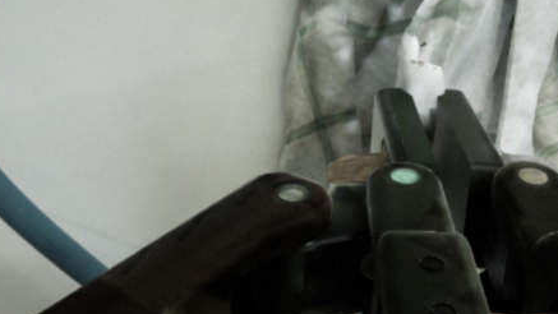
Point <525, 29> is how far from the camera (meters)? Return JSON.
Answer:
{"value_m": 0.203}
Next: point <485, 263> or point <353, 128>, which is closer to the camera? Return JSON.
Answer:
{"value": "point <485, 263>"}
Is the separation between point <370, 63> and the camera under 0.3 meters? Return JSON.
Answer:
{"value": true}
